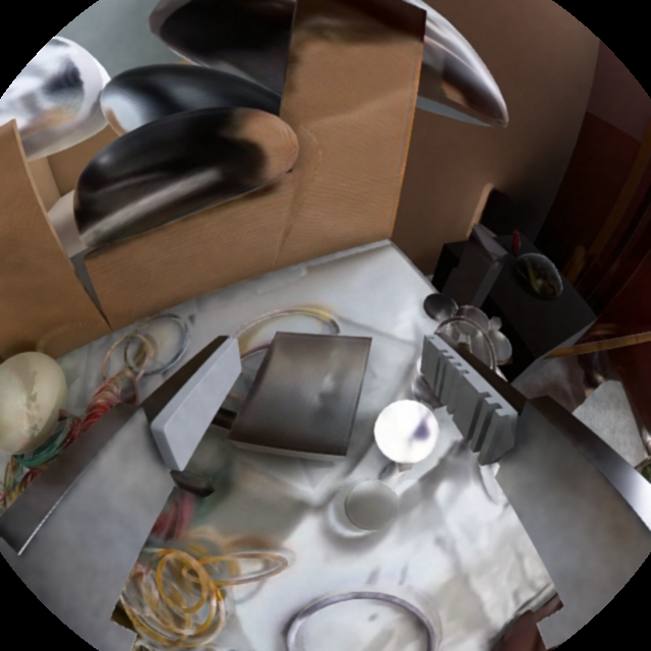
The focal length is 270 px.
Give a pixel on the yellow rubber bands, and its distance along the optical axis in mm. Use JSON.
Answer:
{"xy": [195, 566], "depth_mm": 54}

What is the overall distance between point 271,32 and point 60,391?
0.181m

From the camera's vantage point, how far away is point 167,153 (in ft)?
0.212

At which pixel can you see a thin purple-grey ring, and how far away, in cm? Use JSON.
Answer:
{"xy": [422, 618], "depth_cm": 4.5}

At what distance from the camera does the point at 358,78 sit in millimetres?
74

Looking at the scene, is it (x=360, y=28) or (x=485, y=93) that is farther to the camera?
(x=485, y=93)

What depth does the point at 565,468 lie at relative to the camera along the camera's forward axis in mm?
24

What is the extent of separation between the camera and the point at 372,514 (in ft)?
0.228

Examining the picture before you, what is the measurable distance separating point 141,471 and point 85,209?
3.65 inches

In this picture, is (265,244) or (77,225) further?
(265,244)

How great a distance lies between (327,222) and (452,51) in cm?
13.0

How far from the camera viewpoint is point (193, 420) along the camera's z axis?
0.048 m

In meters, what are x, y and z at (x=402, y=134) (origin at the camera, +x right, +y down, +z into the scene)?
(0.035, -0.088, 0.101)

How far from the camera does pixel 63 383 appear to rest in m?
0.079

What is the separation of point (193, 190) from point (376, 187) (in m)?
0.085

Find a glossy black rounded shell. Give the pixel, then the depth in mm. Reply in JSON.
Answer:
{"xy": [170, 160], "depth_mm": 67}

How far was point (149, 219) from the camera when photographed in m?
0.080

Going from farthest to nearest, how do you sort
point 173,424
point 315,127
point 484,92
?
point 484,92
point 315,127
point 173,424

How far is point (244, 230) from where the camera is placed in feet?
0.355

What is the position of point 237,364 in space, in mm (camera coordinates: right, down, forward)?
(-26, 12, 78)
